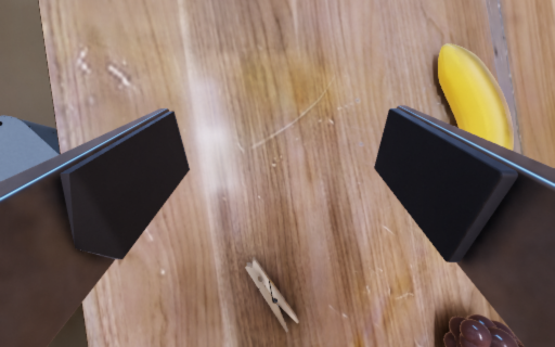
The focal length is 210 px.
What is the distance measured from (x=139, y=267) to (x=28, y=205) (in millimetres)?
176

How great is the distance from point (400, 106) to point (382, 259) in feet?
0.617

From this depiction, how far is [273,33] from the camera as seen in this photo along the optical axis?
205 mm

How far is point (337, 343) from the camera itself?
208 millimetres

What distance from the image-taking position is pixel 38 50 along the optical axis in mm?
923

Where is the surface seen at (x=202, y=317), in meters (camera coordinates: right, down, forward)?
(-0.068, 0.129, 0.188)

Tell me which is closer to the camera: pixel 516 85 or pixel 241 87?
pixel 241 87

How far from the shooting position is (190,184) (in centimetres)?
18.9

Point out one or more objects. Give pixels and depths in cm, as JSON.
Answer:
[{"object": "yellow toy banana", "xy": [466, 98], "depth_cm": 20.8}, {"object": "wooden clothespin", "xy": [274, 296], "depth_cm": 18.9}]

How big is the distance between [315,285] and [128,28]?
29.2 cm

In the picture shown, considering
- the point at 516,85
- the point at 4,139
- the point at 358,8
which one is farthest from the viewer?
the point at 4,139

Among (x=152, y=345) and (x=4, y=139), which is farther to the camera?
(x=4, y=139)

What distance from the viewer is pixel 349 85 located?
0.217 m

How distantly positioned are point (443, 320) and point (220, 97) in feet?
1.089

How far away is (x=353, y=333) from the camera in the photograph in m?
0.211

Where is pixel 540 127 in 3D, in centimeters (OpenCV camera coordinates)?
(32.3, -5.7, 25.7)

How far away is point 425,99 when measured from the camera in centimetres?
23.1

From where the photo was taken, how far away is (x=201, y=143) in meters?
0.191
